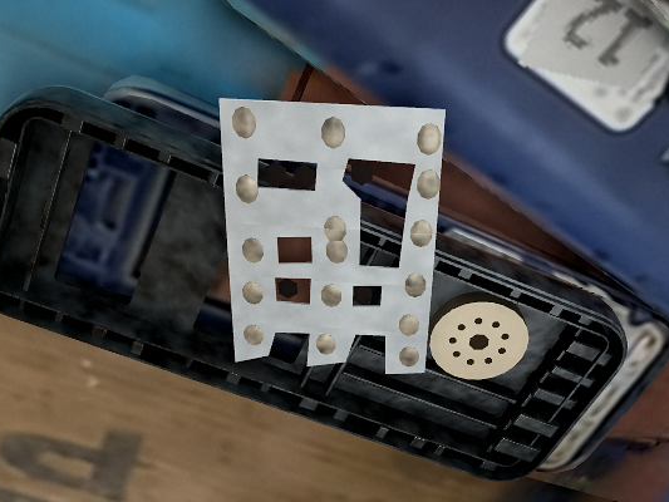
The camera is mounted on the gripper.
Prompt: Let me check the distance from the black phone casing located at <496, 403> to the white keypad sheet located at <407, 321>. (Unit: millimeters)
Response: 32 mm.

Prompt: how far apart point <500, 28> and point <247, 265>
(Unit: millimeters)
Response: 53 mm.

Prompt: Point <216, 175> vs the black phone casing located at <496, 403>, which is nearer the lens?
Response: Point <216, 175>.

